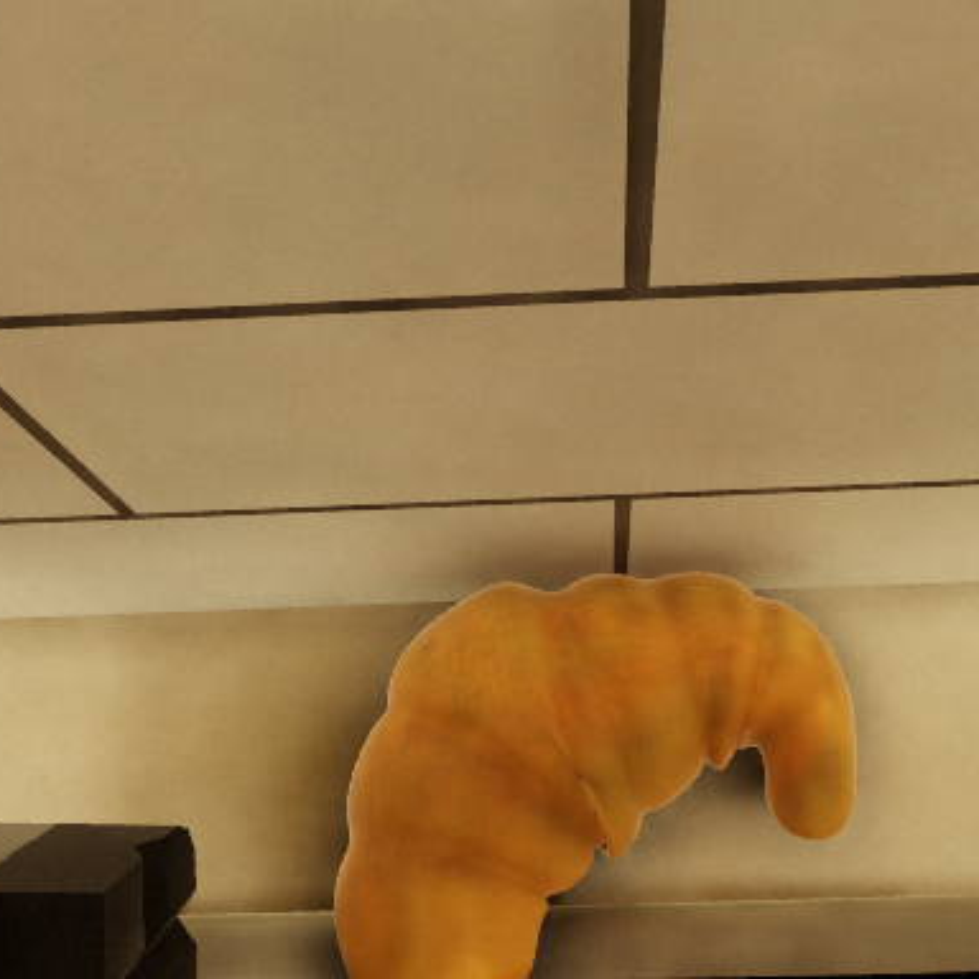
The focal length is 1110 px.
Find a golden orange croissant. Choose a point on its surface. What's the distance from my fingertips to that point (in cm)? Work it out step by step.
Where the fingertips would meet: at (670, 910), depth ≈ 9.1 cm
Golden orange croissant: at (569, 697), depth ≈ 11.6 cm
Ahead = object depth - fingertip depth = 11.6 - 9.1 = 2.5 cm
Right of the fingertips ≈ -0.8 cm
Down from the fingertips ≈ -1.3 cm
Total distance = √(ahead² + right² + down²) = √(2.5² + (-0.8)² + (-1.3)²) = 2.9 cm
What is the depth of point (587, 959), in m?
0.123
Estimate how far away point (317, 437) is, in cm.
9.6
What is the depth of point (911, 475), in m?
0.108
